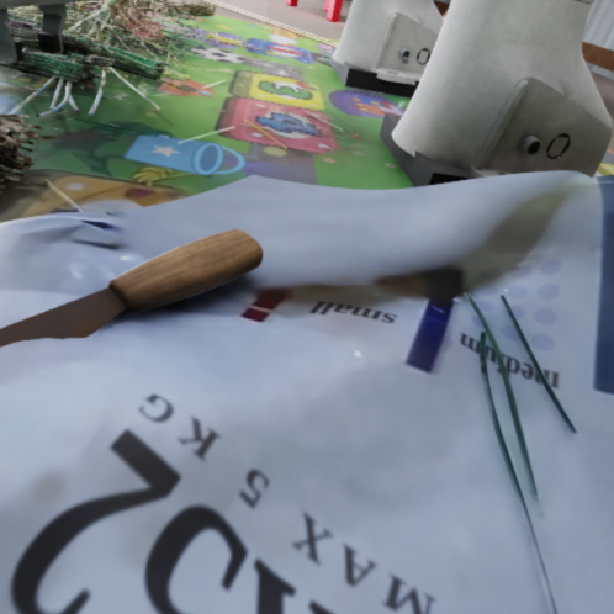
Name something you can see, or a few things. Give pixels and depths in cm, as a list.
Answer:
- curved knife (173, 271): 20.2 cm

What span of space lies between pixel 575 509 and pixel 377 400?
8.1 cm

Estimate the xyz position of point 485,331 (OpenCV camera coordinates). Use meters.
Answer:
(0.088, 0.012, 0.223)

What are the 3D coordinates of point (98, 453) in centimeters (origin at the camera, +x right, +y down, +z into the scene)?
(-6.6, 4.6, 14.3)

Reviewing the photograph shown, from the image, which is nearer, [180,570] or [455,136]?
[180,570]

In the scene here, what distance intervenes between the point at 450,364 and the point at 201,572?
0.13 meters

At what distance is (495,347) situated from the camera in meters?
0.21

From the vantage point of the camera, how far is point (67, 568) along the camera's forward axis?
0.407 ft

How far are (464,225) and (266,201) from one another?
0.14 meters

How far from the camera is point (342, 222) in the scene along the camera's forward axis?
31.6 cm

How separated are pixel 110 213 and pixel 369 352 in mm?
177

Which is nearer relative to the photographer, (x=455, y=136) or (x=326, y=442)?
(x=326, y=442)

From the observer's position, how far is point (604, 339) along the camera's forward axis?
0.707ft

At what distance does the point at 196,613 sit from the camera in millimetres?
126

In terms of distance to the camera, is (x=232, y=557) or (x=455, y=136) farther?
(x=455, y=136)

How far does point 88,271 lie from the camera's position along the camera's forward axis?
0.21 m

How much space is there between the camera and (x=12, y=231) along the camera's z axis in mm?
218

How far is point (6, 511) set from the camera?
0.424 ft
